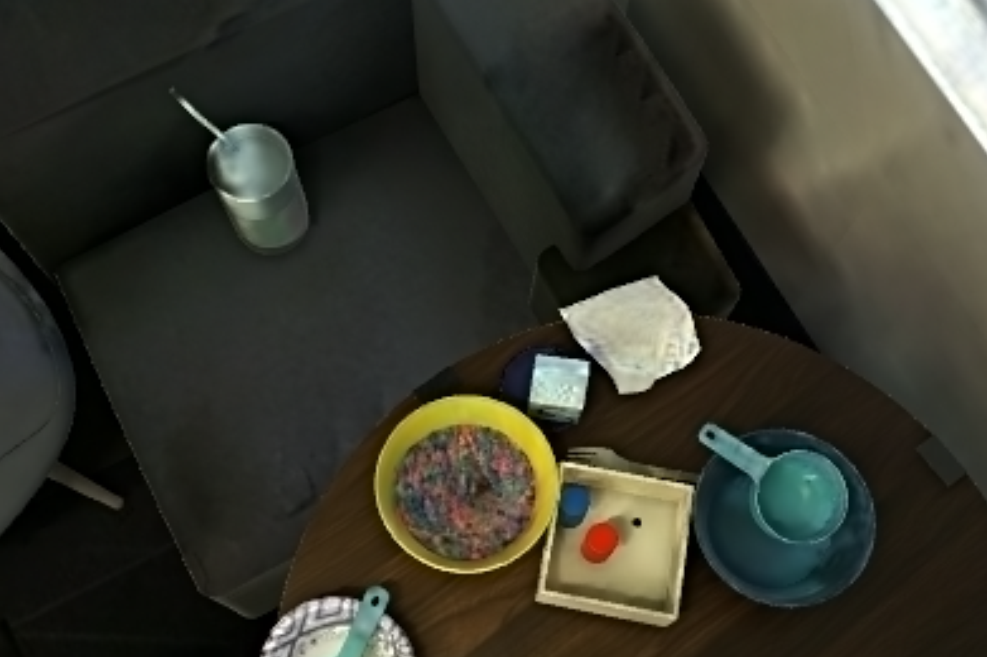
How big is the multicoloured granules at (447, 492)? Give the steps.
True size ≈ 14.0 cm
Edges: (393, 492), (534, 492)
Apparent size = 534 - 393 = 141 px
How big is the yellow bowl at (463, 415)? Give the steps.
True size ≈ 17.6 cm
Edges: (376, 483), (557, 483)
Apparent size = 557 - 376 = 181 px
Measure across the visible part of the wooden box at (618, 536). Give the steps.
True size ≈ 13.9 cm
Edges: (605, 613), (630, 472)
Apparent size = sqrt((630 - 605)^2 + (613 - 472)^2) = 143 px
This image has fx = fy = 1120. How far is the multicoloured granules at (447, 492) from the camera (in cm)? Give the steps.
Distance from the camera = focal length * true size / apparent size = 1120 * 14.0 / 141 = 111.2 cm
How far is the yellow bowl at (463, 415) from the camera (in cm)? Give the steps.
Distance from the camera = focal length * true size / apparent size = 1120 * 17.6 / 181 = 108.9 cm
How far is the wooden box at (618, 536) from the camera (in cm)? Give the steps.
Distance from the camera = focal length * true size / apparent size = 1120 * 13.9 / 143 = 108.9 cm
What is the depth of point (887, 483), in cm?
115.2
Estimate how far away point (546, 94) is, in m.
1.675
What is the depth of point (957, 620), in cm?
111.5
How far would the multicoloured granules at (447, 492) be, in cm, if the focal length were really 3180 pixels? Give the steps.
Distance from the camera = focal length * true size / apparent size = 3180 * 14.0 / 141 = 315.7 cm
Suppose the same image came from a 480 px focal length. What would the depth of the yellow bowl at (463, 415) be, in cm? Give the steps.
Distance from the camera = focal length * true size / apparent size = 480 * 17.6 / 181 = 46.7 cm
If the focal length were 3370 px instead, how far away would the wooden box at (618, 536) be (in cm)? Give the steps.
Distance from the camera = focal length * true size / apparent size = 3370 * 13.9 / 143 = 327.6 cm
